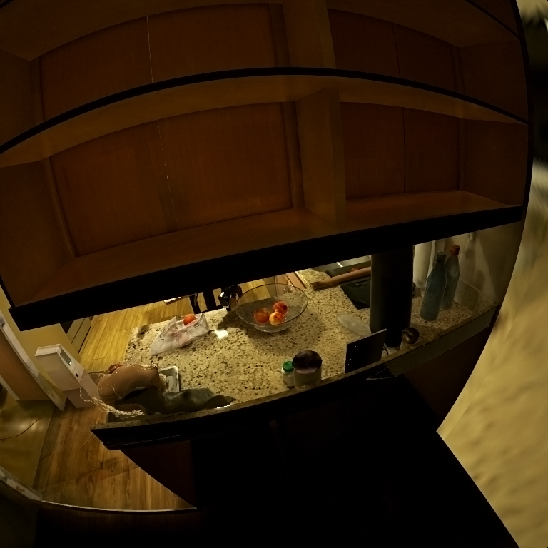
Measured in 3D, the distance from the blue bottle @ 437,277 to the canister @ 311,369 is 61.0 centimetres.
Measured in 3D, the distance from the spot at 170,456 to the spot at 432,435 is 154.0 centimetres.
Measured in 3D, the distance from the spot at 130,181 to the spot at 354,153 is 65.8 centimetres.
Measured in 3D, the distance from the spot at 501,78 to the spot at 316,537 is 215.6 centimetres.
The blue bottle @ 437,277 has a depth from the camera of 88.7 centimetres.
